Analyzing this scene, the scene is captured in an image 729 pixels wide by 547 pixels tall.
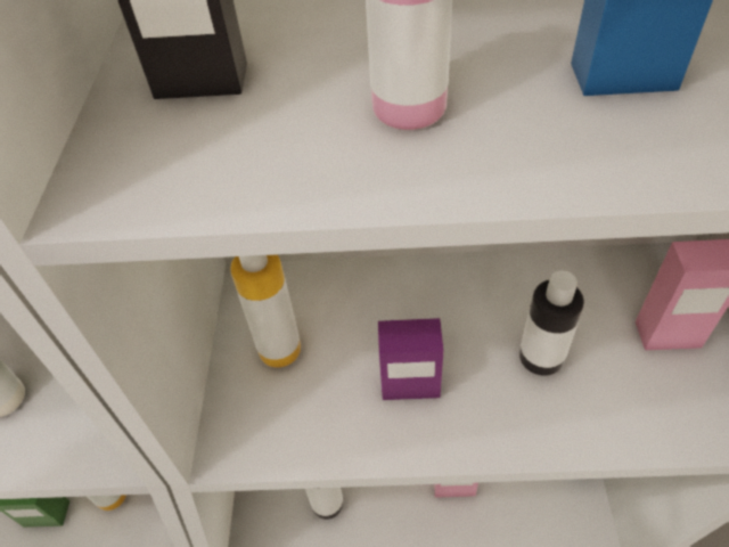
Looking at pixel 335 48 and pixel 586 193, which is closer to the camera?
pixel 586 193

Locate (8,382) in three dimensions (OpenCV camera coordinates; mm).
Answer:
(-390, 119, 693)

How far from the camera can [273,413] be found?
69.5 centimetres

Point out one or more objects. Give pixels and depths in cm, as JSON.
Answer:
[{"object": "stock carton", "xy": [406, 340], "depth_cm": 63.2}, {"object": "bottle", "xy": [271, 327], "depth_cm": 66.6}]

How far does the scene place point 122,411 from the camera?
52.5 centimetres

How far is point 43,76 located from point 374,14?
0.707ft

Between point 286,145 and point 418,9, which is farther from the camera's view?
point 286,145

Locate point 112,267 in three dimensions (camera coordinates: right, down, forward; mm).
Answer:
(-196, -5, 491)

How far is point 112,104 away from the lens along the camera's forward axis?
1.489 feet

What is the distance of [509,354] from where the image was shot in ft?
2.38

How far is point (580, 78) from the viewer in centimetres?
43.2

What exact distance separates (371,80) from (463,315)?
41.7cm

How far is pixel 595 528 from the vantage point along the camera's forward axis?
0.95m

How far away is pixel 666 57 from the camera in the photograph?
40.6 cm

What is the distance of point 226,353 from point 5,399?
0.790 ft

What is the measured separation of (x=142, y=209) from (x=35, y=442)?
1.445ft

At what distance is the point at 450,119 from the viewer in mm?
420

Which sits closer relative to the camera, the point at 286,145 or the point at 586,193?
the point at 586,193
